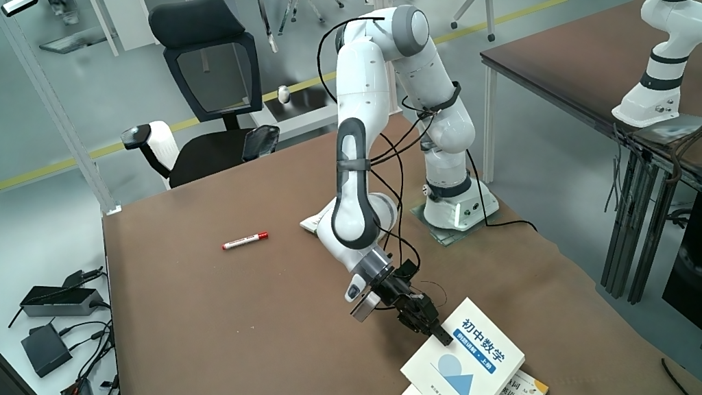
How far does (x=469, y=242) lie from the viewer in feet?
5.021

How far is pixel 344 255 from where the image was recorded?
1.151 m

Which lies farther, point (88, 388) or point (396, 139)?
point (396, 139)

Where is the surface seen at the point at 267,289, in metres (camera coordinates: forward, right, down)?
(1.494, -0.236, 0.259)

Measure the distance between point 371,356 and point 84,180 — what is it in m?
1.464

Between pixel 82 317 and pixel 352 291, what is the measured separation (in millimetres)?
874

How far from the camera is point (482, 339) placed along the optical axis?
45.38 inches

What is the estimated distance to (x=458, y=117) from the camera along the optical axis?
1.297 m

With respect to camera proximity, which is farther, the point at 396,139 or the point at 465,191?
the point at 396,139

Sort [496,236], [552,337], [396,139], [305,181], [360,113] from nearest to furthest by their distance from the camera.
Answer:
[360,113], [552,337], [496,236], [305,181], [396,139]

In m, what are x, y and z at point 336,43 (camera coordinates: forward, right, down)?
(1.183, -0.033, -0.342)

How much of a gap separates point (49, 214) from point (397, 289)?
1482 mm

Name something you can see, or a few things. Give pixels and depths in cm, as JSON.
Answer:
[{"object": "office chair", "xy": [230, 55], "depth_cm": 260.9}]

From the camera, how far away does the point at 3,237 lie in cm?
189.1

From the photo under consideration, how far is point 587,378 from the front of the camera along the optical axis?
1.164m

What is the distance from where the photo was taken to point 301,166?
6.358ft

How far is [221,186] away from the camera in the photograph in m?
1.909

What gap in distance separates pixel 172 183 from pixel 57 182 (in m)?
0.498
